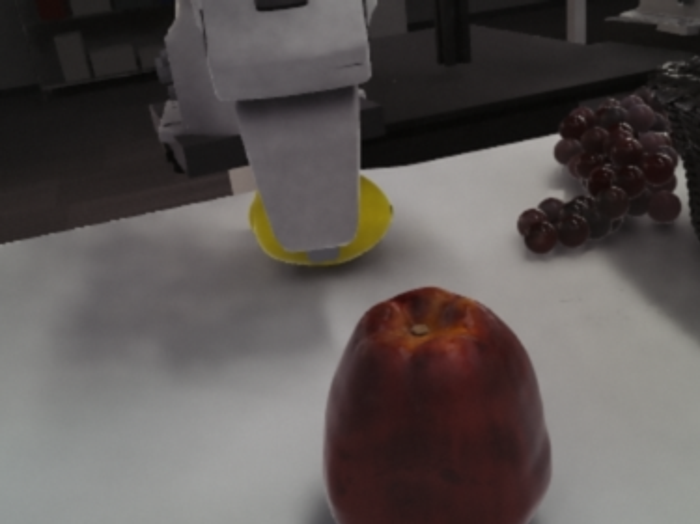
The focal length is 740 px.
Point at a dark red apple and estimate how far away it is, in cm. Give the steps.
Pixel: (413, 360)
Opposite edges: (324, 412), (543, 412)
Size in pixels = 543 - 324 = 219 px
Physical size ~ 6.5 cm
Distance = focal length * physical size / size in pixels = 740 * 6.5 / 219 = 22.0 cm
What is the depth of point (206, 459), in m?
0.296
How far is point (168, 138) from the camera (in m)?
0.618
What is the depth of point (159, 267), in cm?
48.0
